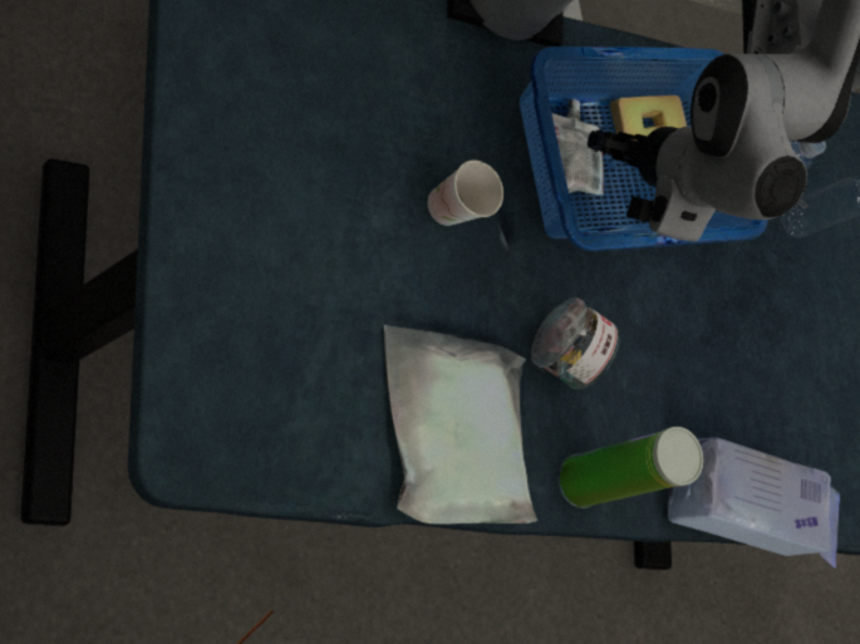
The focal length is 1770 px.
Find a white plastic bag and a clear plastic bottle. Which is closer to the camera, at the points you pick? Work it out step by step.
White plastic bag: pixel (471, 387), depth ≈ 211.9 cm
Clear plastic bottle: pixel (817, 219), depth ≈ 245.5 cm
Compare the depths: 211.9 < 245.5
Answer: white plastic bag
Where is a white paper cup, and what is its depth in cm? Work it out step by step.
Position in the image: (477, 181)
Edges: (439, 223), (495, 173)
Size in the image = √((495 − 439)² + (223 − 173)²) = 75 px
Actual size ≈ 9.5 cm
Depth = focal length × actual size ÷ size in the image = 1770 × 9.5 ÷ 75 = 224.2 cm
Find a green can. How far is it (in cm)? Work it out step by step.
Position in the image: (585, 482)
Edges: (606, 447), (619, 499)
Size in the image = √((619 − 606)² + (499 − 447)²) = 54 px
Actual size ≈ 6.6 cm
Depth = focal length × actual size ÷ size in the image = 1770 × 6.6 ÷ 54 = 216.3 cm
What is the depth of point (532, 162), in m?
2.278
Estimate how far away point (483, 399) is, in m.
2.122
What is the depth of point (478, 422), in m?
2.107
